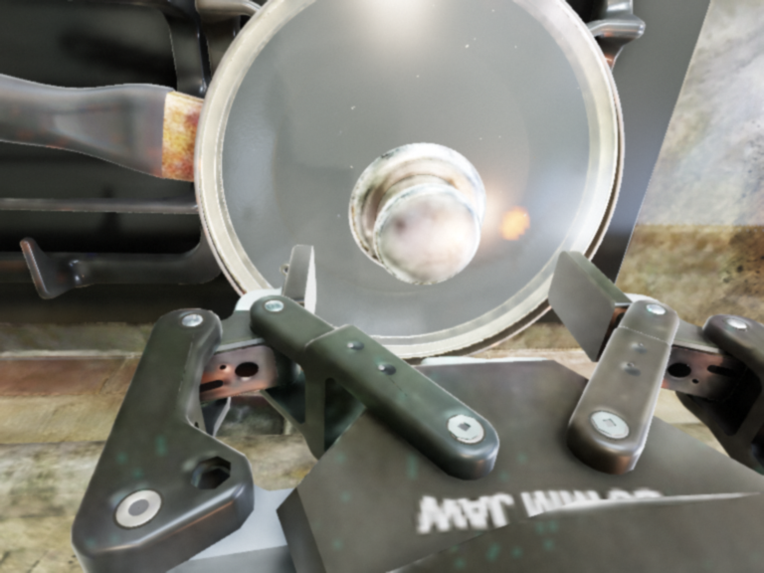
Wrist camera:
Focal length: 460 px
What would it take, sideways and vertically, for the arm to point at the grate at column 18, row 265 in centimeters? Reply in plain English.

24.4 cm to the left and 5.7 cm down should do it.

What would it take, sideways and vertically, for the arm to point at the point at column 241, row 437 in centimeters? Reply in plain English.

8.9 cm to the left and 10.5 cm down should do it.

What would it take, sideways and vertically, for the arm to point at the point at column 506, row 344 in centimeters? Reply in plain English.

10.0 cm to the right and 16.3 cm down should do it.

If I wanted my jaws lined up with the point at column 740, row 235, how far would I slide sideways in centimeters? Reply in plain English.

27.3 cm to the right, more or less.

How deep is the point at column 241, row 437 relative to the fingertips, in the gripper's pointing direction in centimeters? Reply in plain English.

That'd be 1.2 cm.

remaining fingertip advance to the grate at column 18, row 265 in centimeters? Reply in plain English.

12.1 cm or so.

How far ahead of the fingertips, along the approach axis, is the point at column 506, row 344 in centimeters? Reply in plain English.

15.3 cm in the pointing direction.

